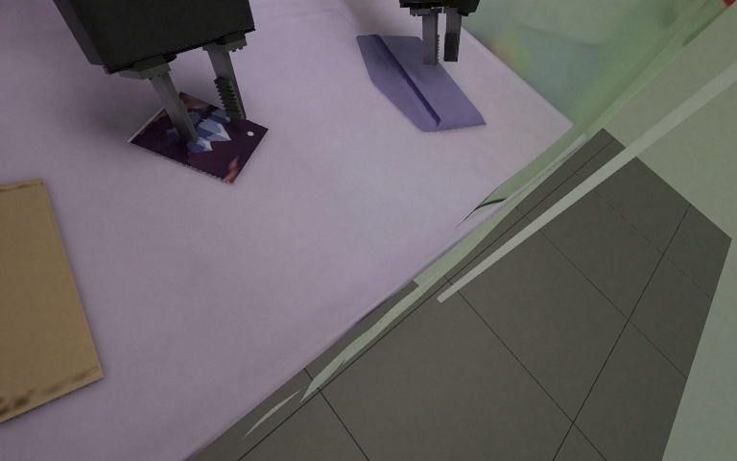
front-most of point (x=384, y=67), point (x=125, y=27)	point (x=125, y=27)
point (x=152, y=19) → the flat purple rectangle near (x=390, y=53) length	391 millimeters
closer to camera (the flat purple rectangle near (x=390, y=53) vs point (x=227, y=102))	point (x=227, y=102)
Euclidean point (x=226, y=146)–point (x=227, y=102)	44 millimeters
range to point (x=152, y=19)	268 millimeters
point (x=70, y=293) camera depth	258 millimeters
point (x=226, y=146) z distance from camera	373 millimeters
